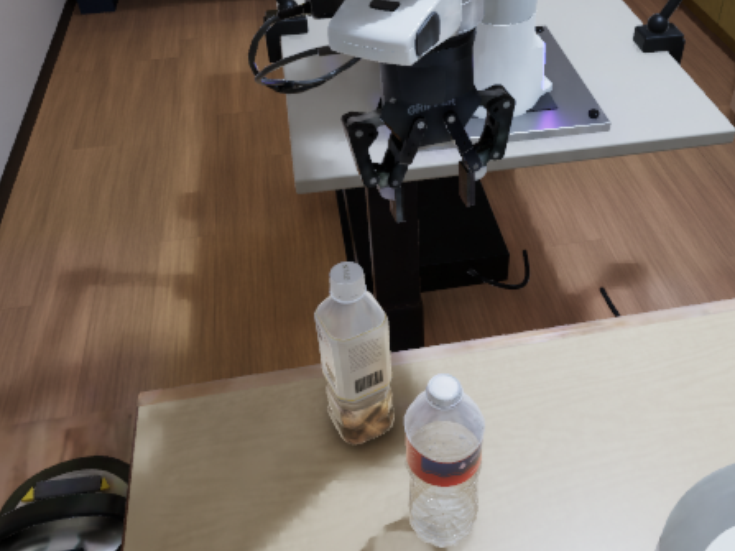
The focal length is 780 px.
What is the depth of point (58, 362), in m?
1.853
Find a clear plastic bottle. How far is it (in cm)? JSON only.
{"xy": [439, 504], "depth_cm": 67.0}
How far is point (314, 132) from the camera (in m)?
1.129
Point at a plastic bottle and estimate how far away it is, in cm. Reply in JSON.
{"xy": [349, 346], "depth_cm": 70.1}
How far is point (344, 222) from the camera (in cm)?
208.9
